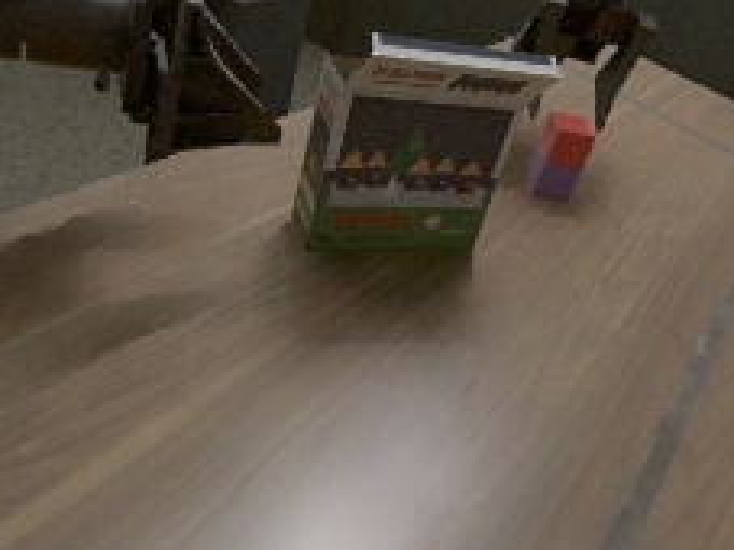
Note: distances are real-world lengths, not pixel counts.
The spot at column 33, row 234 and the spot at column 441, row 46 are 316 mm apart.
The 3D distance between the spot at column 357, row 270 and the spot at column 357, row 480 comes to 204 mm.
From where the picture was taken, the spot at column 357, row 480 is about 492 mm away.
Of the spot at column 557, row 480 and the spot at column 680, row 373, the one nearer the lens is the spot at column 557, row 480.
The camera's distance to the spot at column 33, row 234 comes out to 607 mm.
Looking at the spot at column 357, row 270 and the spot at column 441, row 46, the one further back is the spot at column 357, row 270.
